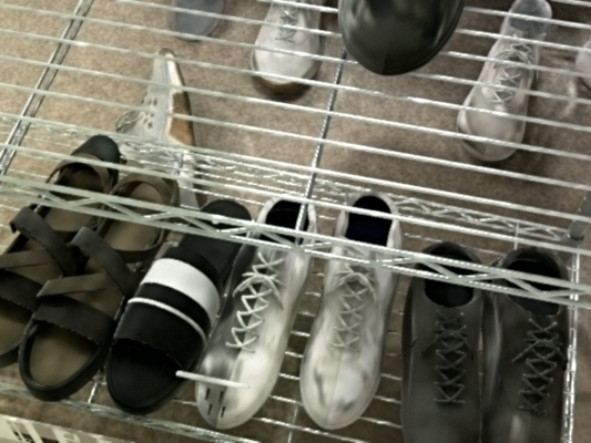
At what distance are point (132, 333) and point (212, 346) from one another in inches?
3.67

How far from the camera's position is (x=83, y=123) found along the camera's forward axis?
57.59 inches

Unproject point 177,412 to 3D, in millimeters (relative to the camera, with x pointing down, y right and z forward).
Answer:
(259, -159, 1177)

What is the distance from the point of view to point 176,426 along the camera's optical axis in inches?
40.08

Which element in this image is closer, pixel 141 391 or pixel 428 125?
pixel 141 391

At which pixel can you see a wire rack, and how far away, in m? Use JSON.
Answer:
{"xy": [568, 245], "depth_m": 1.196}

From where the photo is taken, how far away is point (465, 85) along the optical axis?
1.527 metres

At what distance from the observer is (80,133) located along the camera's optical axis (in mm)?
1257

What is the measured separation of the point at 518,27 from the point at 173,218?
2.413ft

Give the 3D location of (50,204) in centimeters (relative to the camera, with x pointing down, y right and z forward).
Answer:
(-1.3, -19.1, 67.7)

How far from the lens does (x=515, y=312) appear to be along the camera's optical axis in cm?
101.9

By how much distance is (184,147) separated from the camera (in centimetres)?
68.3

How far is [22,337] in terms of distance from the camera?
3.418ft

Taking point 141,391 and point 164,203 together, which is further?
point 164,203

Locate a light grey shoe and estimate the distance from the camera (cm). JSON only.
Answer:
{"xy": [339, 362], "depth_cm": 100.5}

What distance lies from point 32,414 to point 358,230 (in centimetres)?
50.4

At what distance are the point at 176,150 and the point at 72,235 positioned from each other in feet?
0.756

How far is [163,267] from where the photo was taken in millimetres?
1032

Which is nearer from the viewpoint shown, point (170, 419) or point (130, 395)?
point (130, 395)
